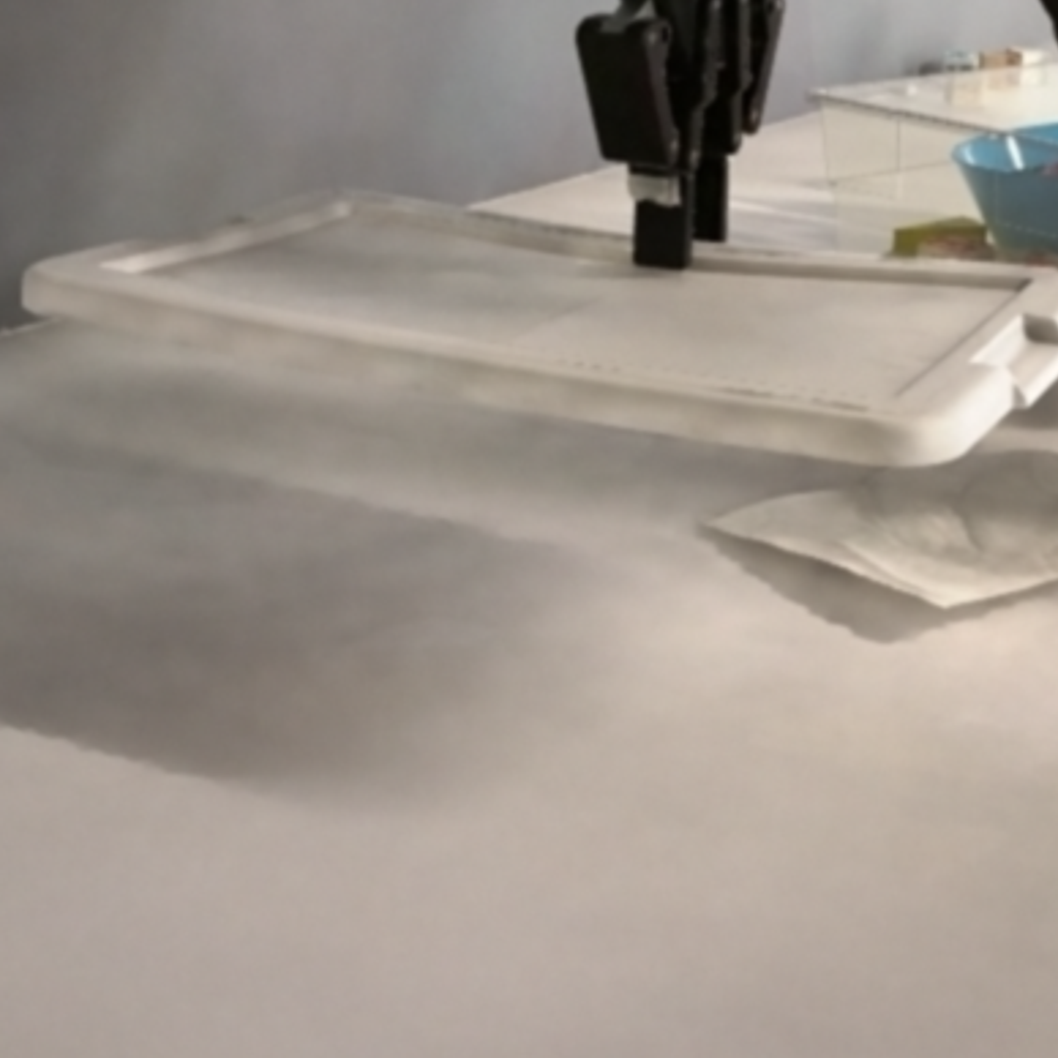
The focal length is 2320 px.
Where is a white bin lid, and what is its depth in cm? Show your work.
Location: (786, 364)
Opposite edges: (36, 262), (1057, 377)
Size in pixels = sqrt((1057 - 36)**2 + (377 - 262)**2) = 1027 px
True size ~ 34.7 cm
Distance = focal length * true size / size in pixels = 2320 * 34.7 / 1027 = 78.4 cm
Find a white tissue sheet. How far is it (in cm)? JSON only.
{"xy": [1037, 497], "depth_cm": 94.0}
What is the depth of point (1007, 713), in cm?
75.1
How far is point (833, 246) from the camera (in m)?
1.403
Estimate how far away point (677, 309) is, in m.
0.818
